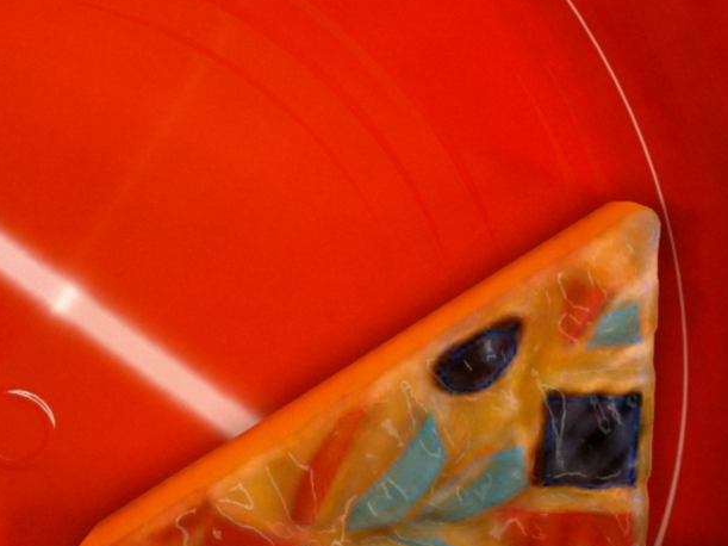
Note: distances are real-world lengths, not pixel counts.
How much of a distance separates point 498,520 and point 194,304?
0.04 meters

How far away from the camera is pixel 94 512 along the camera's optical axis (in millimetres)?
103

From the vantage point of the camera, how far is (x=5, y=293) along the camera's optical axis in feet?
0.33

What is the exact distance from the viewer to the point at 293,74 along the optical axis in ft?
0.32

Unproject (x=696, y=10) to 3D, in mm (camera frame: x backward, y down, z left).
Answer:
(-89, -25, -32)

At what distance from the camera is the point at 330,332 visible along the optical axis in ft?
0.33

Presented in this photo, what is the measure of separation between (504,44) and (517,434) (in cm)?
4.0

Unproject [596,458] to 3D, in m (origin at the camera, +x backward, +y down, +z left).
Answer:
(-0.088, 0.018, -0.022)

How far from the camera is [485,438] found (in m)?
0.09

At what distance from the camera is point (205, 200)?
0.10m

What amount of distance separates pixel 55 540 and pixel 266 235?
43 mm

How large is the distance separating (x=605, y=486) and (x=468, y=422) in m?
0.01

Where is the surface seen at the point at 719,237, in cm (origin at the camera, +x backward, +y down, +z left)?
(-9.7, -0.4, -3.7)

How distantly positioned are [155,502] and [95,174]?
0.04 m

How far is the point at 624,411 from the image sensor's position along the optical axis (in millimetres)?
87

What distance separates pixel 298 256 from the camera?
0.325 feet

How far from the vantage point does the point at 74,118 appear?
3.80 inches
